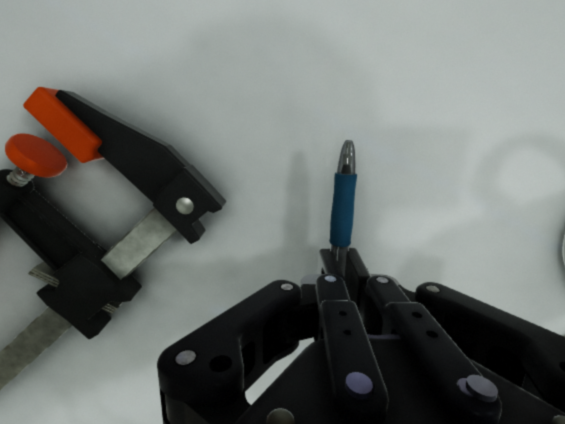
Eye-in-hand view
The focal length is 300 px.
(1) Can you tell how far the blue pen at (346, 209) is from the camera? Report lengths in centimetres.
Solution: Roughly 15 cm
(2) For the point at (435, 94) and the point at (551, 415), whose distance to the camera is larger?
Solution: The point at (435, 94)
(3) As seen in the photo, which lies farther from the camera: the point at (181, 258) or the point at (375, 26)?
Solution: The point at (181, 258)
